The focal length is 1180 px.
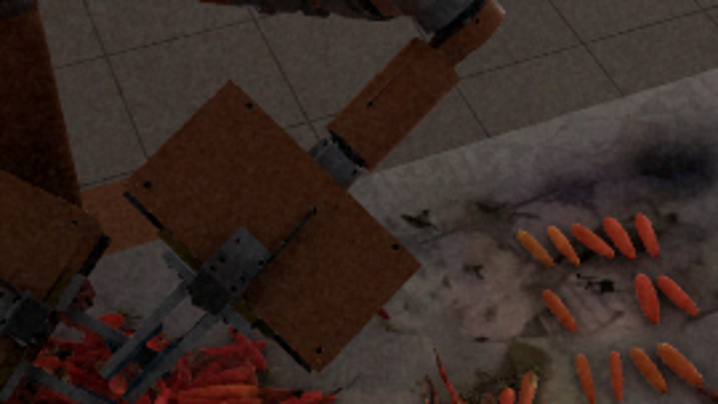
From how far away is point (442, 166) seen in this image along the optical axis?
112.1cm

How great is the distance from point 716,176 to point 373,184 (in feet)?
1.095

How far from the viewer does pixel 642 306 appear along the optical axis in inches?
40.01

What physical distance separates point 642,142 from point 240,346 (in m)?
0.448

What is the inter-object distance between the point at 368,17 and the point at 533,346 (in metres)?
0.335

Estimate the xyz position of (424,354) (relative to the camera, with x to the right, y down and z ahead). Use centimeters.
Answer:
(5.5, 12.7, 98.9)

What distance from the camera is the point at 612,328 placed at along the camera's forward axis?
100.9cm

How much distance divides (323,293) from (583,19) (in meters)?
1.785

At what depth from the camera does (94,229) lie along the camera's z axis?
760 millimetres

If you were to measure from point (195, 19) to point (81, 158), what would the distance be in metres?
0.399

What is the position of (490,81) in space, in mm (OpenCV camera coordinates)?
(254, -233, 2239)

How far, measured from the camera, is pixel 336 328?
693 millimetres

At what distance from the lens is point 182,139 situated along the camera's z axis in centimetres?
68.8

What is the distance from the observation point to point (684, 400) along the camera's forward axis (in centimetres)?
96.6

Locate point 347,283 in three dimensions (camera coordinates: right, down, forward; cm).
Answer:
(-0.6, 4.7, 69.4)

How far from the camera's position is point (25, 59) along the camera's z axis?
104.3 cm

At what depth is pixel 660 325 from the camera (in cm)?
101.2

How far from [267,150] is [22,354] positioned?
19.2 cm
